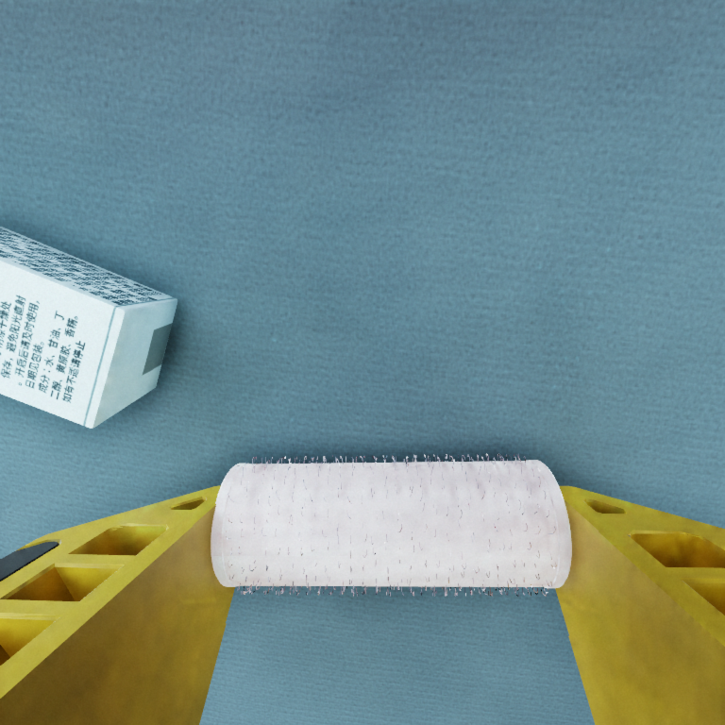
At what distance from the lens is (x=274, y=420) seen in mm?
101

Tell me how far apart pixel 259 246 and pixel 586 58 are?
7.4 centimetres

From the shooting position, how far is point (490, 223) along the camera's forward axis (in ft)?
0.278

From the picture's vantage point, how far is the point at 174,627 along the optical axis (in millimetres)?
67

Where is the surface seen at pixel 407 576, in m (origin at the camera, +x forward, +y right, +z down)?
(0.078, 0.009, 0.042)

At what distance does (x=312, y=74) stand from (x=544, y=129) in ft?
0.156

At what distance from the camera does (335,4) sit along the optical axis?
7.7 centimetres

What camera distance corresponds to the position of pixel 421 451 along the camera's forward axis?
0.101 meters

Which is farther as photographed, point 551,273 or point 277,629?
point 277,629

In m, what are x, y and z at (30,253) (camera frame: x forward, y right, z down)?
(0.081, -0.068, -0.022)

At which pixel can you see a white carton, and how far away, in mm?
[85, 355], 74 mm

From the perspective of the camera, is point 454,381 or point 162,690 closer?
point 162,690

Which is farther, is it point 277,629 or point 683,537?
point 277,629

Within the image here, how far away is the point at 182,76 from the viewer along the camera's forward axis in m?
0.082

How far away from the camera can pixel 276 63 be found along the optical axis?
0.263ft

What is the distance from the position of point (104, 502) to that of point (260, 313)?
7.0 cm

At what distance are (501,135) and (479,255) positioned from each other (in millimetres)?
23

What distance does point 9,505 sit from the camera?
111mm
